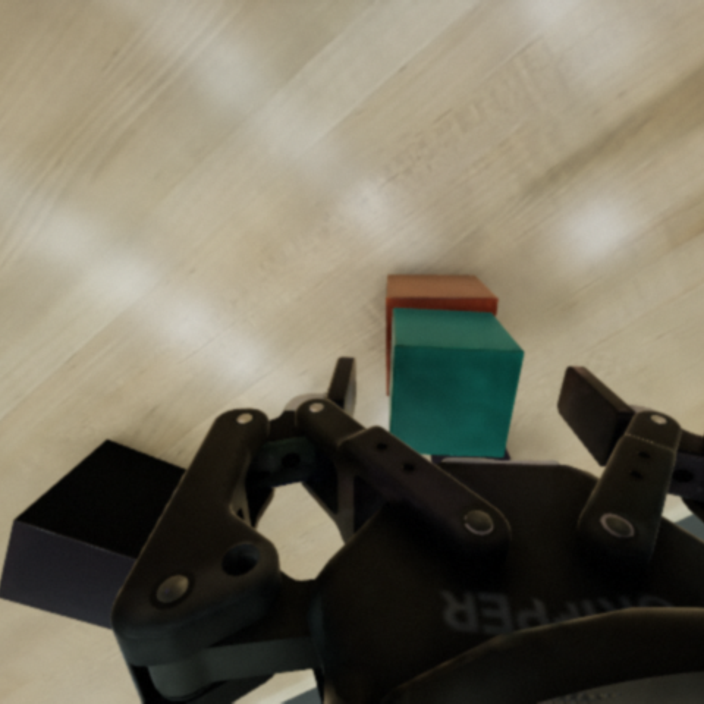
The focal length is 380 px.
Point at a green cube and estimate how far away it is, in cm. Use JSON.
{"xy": [449, 349], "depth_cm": 12.7}
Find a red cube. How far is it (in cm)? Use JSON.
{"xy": [478, 298], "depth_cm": 16.6}
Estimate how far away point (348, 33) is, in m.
0.168
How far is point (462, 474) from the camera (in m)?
0.089
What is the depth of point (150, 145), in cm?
18.4
